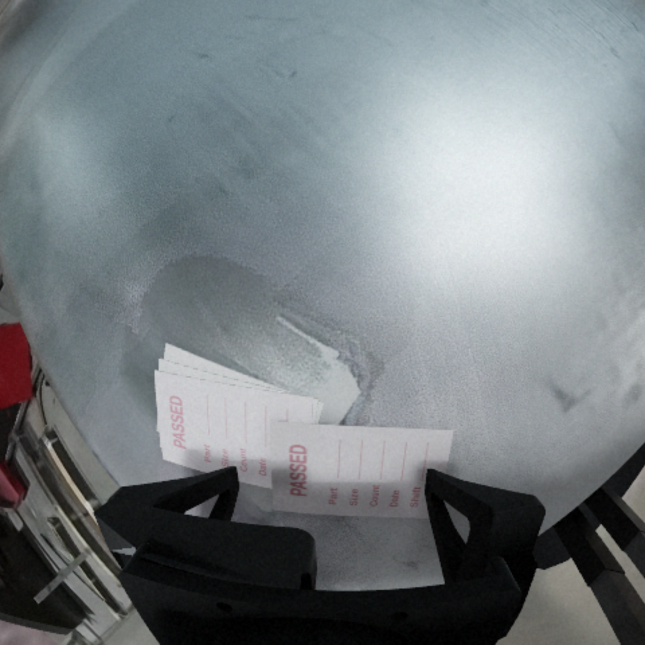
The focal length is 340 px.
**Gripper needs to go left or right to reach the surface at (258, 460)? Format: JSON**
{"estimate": "left"}

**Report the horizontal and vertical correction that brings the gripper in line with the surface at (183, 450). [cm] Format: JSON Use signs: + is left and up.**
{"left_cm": 9, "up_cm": 0}

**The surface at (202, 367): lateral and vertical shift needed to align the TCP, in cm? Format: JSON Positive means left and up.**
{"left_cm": 7, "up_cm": 6}

